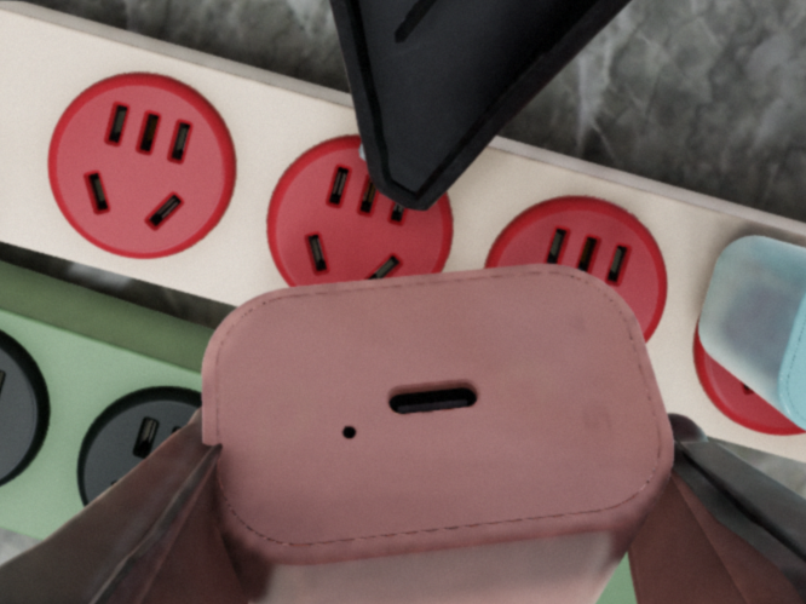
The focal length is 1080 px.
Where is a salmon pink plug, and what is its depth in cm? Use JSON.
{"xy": [472, 460], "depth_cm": 9.6}
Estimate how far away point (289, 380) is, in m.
0.101
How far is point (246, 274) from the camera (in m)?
0.218
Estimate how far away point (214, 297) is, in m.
0.219
